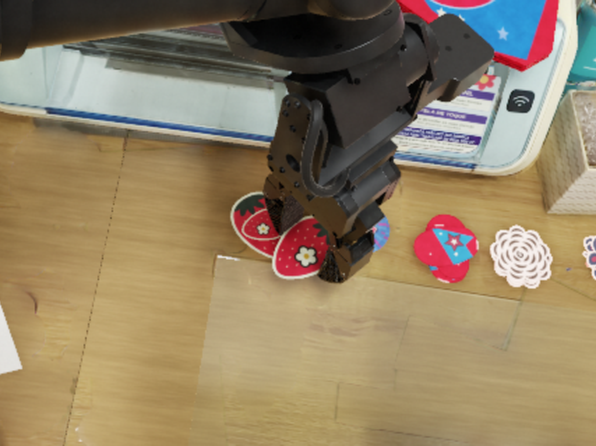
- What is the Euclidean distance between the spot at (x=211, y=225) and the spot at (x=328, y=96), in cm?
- Estimated: 30.9 cm.
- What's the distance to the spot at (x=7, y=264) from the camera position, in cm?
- 70.6 cm from the camera.
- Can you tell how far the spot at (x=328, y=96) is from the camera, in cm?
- The spot at (x=328, y=96) sits about 45.8 cm away.
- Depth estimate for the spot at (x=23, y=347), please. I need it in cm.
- Its depth is about 67.8 cm.
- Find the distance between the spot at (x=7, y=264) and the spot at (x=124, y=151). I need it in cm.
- It comes to 14.7 cm.
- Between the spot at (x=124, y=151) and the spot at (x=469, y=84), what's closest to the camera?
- The spot at (x=469, y=84) is in front.
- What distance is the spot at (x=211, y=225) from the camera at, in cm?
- About 74.3 cm.
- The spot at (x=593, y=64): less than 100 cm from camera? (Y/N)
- Y
